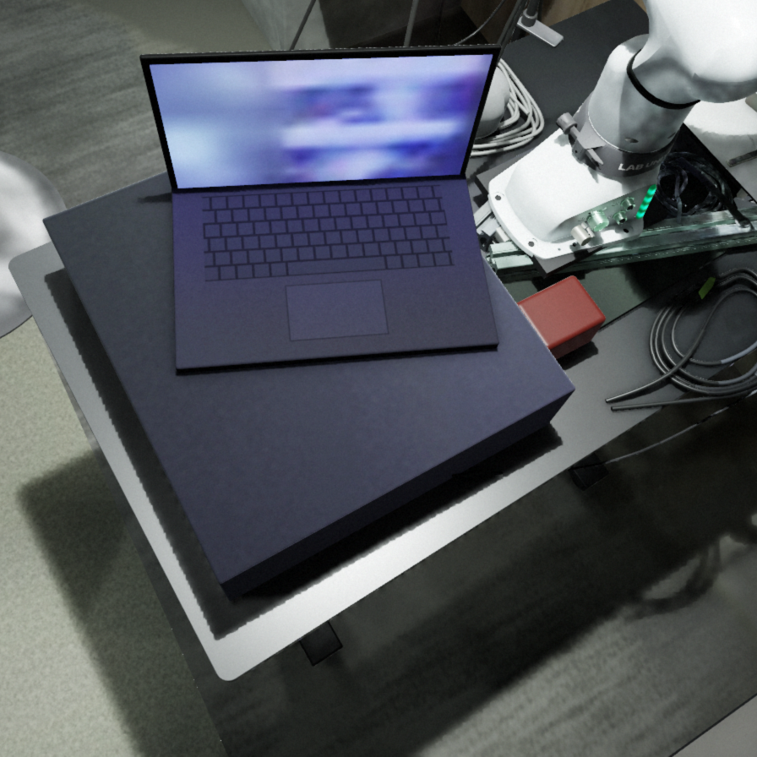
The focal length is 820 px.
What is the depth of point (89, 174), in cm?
218.1
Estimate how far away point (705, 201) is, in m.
1.18
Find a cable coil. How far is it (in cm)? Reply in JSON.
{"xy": [740, 389], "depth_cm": 106.1}
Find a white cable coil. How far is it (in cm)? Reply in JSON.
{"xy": [530, 104], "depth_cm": 123.3}
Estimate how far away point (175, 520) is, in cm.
94.2
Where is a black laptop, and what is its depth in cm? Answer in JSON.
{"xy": [304, 209], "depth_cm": 97.3}
